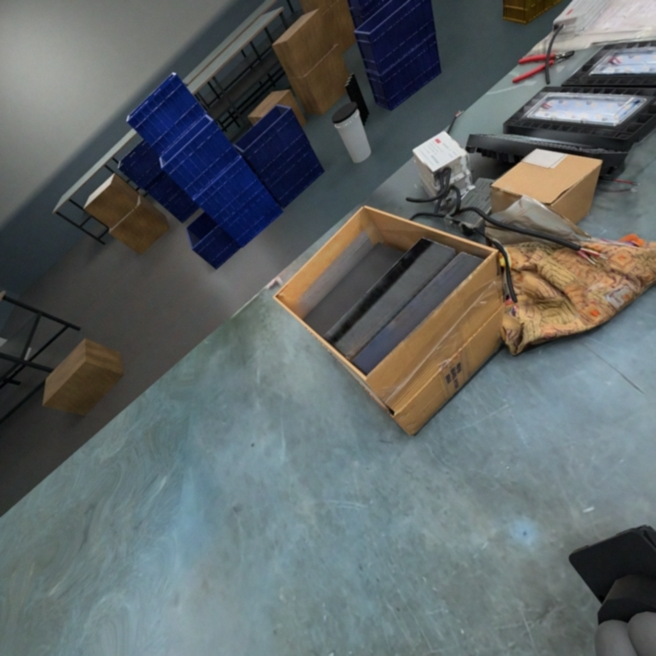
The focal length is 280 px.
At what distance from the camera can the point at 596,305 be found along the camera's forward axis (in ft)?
1.343

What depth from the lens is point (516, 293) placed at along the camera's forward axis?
18.84 inches

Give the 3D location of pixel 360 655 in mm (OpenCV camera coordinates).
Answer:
(42, 428, 372)

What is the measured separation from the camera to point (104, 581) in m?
0.624

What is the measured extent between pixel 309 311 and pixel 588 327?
0.420 metres

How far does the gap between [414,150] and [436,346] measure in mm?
534

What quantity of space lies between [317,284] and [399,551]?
1.378 feet

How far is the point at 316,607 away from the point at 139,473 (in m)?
0.570

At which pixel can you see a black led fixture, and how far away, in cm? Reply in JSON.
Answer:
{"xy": [631, 72], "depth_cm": 55.9}

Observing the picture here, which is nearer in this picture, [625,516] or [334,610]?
[625,516]

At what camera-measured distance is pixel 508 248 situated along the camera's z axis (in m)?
0.491

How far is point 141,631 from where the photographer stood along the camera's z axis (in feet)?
1.734

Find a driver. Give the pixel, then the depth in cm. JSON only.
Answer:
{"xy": [450, 158], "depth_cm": 58.4}

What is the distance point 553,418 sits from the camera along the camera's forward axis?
0.395 metres

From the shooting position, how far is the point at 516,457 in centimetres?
39.4

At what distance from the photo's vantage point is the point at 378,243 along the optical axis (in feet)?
1.674

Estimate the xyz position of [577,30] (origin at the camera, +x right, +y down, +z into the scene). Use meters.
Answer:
(0.655, -0.781, 0.747)

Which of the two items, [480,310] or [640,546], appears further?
[480,310]

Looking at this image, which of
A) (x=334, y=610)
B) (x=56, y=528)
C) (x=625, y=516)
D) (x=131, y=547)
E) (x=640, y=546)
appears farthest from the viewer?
(x=56, y=528)
